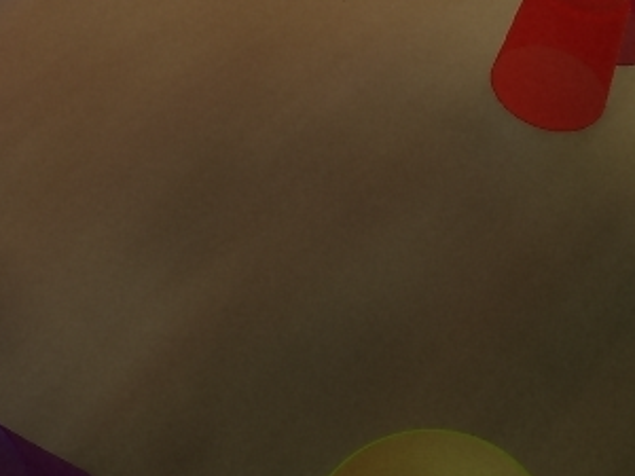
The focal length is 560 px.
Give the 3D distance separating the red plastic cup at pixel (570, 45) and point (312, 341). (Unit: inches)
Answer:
7.8
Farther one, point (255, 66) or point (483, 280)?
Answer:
point (255, 66)
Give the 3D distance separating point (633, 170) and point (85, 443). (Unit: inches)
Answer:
13.1
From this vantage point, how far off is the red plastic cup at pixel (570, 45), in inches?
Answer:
10.0
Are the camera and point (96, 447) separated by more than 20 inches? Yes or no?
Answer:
no
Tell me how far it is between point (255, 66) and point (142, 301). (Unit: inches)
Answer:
6.5
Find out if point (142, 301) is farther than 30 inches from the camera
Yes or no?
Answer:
no
